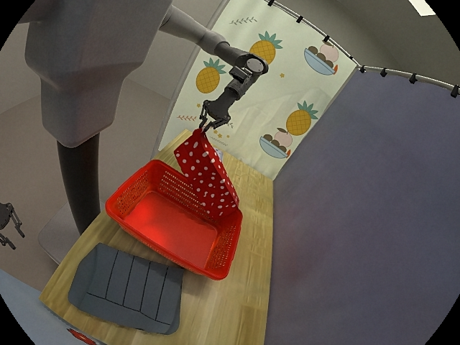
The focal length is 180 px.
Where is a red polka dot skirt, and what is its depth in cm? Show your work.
Location: (221, 194)
Edge pixels: (189, 183), (223, 166)
Span in the image = sqrt((223 - 189)**2 + (183 - 166)**2) = 38 px
Real span ~ 11.6 cm
Depth = focal length * real span / span in the image = 180 * 11.6 / 38 = 54.9 cm
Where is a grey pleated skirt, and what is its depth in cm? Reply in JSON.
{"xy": [111, 294], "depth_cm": 27.7}
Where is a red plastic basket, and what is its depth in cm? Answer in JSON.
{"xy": [167, 225], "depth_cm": 51.8}
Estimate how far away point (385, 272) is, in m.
0.220
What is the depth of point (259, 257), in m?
0.605
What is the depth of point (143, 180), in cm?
50.9
